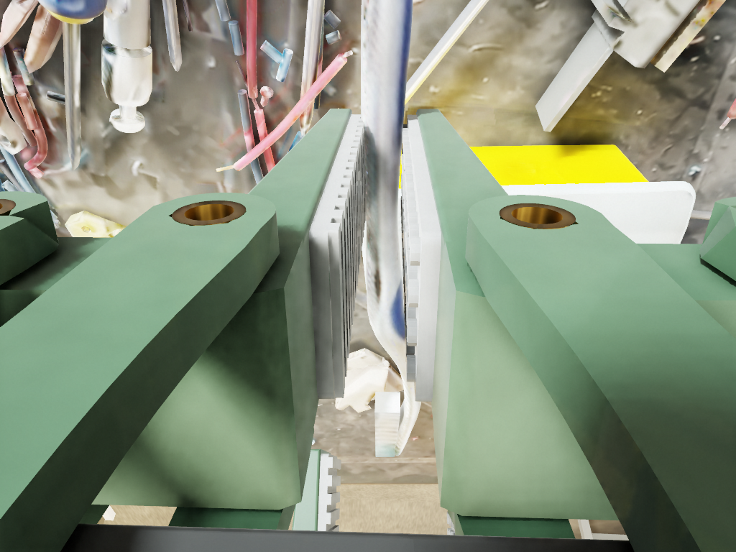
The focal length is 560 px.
Q: At what distance from the camera does the red wire offcut at <323, 80> appear, in centimeters?
A: Roughly 19.9 cm
Q: quick check: the spot at <327, 132> or the spot at <415, 317> closer to cam?
A: The spot at <415, 317>
Q: Camera-to-spot at <446, 206> range, in centimeters?
A: Roughly 6.1 cm
Q: How far is the spot at <517, 129> from me, looking through this camera, in centimeters?
A: Roughly 22.6 cm
Q: camera distance: the spot at <372, 351> less than the spot at <402, 349>? (yes/no)
A: No
Q: I want to know how far the spot at <310, 420> is from the camera. (Unit: centimeters)
A: Roughly 6.0 cm
Q: Work out how far the red wire offcut at <323, 80> is from the spot at <517, 129>. (Unit: centimeters)
A: Roughly 8.2 cm
